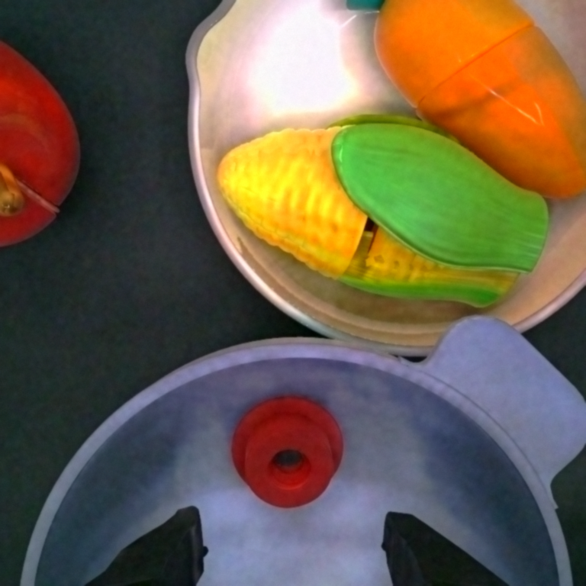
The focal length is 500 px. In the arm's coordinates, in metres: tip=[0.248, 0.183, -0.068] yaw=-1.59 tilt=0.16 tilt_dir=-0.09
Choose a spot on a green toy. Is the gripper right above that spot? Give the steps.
Green toy: at (511, 221)
Where the gripper would land: (292, 491)
Error right in the image ≈ 0.052 m
Error up in the image ≈ 0.074 m
Image right, in the arm's axes = (cos(yaw), sin(yaw)) = (cos(-1.59), sin(-1.59)) = (-0.019, -1.000)
Image up, in the arm's axes = (-sin(yaw), cos(yaw)) = (1.000, -0.019)
Move = error right * image right + error up * image up = 0.052 * (-0.019, -1.000) + 0.074 * (1.000, -0.019) = (0.073, -0.053) m
Target = tip + move = (0.248, 0.183) + (0.073, -0.053) = (0.321, 0.130) m
Distance to move = sqrt(0.073^2 + (-0.053)^2) = 0.090 m
Lined up (within 0.02 m)? 0.090 >= 0.02, so no
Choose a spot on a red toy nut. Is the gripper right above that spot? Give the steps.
Red toy nut: at (262, 431)
Where the gripper would land: (292, 491)
Error right in the image ≈ -0.008 m
Error up in the image ≈ 0.018 m
Image right, in the arm's axes = (cos(yaw), sin(yaw)) = (cos(-1.59), sin(-1.59)) = (-0.019, -1.000)
Image up, in the arm's axes = (-sin(yaw), cos(yaw)) = (1.000, -0.019)
Move = error right * image right + error up * image up = -0.008 * (-0.019, -1.000) + 0.018 * (1.000, -0.019) = (0.018, 0.008) m
Target = tip + move = (0.248, 0.183) + (0.018, 0.008) = (0.266, 0.191) m
Distance to move = sqrt(0.018^2 + 0.008^2) = 0.01970 m
Lined up (within 0.02 m)? 0.01970 < 0.02, so yes
